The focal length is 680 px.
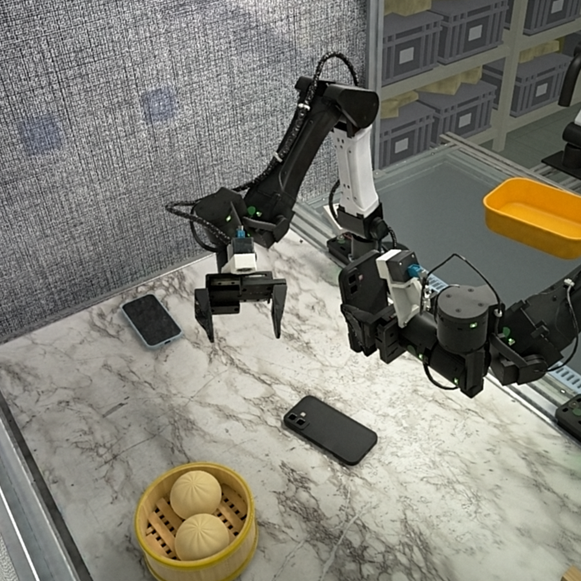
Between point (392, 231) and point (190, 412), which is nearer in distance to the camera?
point (190, 412)

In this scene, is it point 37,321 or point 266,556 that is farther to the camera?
point 37,321

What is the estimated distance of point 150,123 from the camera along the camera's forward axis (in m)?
1.335

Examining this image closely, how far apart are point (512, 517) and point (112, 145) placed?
37.87 inches

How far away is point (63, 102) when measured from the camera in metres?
1.215

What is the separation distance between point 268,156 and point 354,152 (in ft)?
1.293

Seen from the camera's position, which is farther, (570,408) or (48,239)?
(48,239)

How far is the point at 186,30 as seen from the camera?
4.203 feet

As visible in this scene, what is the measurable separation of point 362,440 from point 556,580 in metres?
0.330

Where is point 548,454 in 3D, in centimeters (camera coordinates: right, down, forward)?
(39.7, 25.3, 103.9)

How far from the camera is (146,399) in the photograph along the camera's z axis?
117.4cm

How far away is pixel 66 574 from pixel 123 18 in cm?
103.5

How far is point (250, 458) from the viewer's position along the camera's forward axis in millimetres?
1064

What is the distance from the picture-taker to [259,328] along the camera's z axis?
4.265ft

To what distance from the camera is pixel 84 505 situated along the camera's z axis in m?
1.012

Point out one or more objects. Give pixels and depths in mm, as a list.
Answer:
- black phone case [332,425]: 1093 mm
- wooden block [571,576]: 873 mm
- orange tub [548,230]: 1383 mm

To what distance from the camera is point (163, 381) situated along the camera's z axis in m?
1.205

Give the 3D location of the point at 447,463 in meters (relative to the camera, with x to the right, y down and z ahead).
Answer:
(0.241, 0.265, 1.037)
